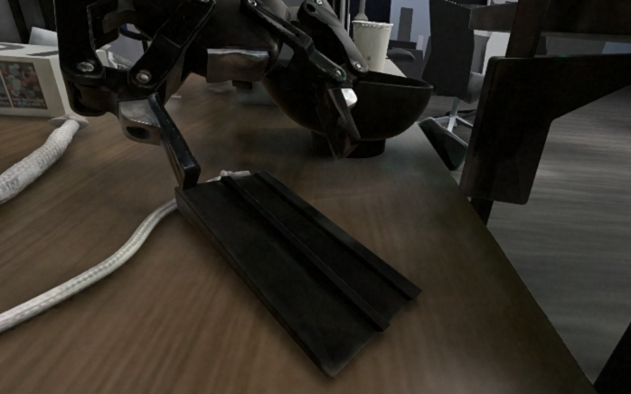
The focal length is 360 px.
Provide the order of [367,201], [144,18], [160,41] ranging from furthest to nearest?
[367,201] → [144,18] → [160,41]

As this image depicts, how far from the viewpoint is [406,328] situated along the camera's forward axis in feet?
0.47

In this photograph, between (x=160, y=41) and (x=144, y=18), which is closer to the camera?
(x=160, y=41)

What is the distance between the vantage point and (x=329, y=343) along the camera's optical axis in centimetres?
13.3

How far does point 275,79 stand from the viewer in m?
0.23

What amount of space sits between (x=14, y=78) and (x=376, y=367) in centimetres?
45.2

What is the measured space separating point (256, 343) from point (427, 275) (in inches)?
3.58

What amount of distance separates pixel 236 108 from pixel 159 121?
0.35 meters

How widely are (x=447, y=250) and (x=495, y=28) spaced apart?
210 mm

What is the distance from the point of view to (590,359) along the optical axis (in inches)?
32.58

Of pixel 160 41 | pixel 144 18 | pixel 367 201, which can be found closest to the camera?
pixel 160 41

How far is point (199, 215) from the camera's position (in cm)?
20.5

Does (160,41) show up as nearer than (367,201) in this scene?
Yes

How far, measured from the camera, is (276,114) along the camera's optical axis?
1.609 feet

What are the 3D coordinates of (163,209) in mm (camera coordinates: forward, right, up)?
(226, -86, -9)

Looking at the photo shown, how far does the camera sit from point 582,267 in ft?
3.92

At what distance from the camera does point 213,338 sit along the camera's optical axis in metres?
0.14

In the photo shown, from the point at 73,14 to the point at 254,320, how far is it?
0.477ft

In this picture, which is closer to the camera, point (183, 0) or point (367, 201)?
point (183, 0)

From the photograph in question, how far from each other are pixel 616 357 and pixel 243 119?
431 millimetres

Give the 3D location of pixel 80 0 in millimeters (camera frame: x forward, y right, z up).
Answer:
(172, -95, 81)

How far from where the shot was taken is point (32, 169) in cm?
26.4

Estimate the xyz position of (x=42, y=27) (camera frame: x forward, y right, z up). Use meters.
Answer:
(0.506, -0.324, 0.202)
